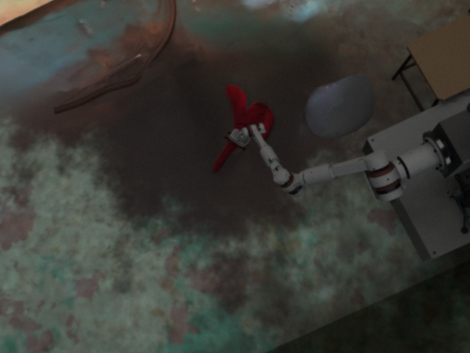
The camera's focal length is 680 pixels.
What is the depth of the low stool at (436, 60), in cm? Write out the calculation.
True size ≈ 29.2 cm
Endpoints: (424, 34), (453, 95)
Size in pixels = √((453 − 424)² + (95 − 34)²) = 68 px
Distance from the camera = focal length × true size ÷ size in pixels = 680 × 29.2 ÷ 68 = 292.0 cm
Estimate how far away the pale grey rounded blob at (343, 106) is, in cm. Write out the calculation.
True size ≈ 33.4 cm
Endpoints: (306, 120), (374, 96)
Size in pixels = √((374 − 306)² + (120 − 96)²) = 72 px
Distance from the camera = focal length × true size ÷ size in pixels = 680 × 33.4 ÷ 72 = 315.4 cm
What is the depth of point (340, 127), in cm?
318.5
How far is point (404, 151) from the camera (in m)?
2.83
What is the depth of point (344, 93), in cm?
320.2
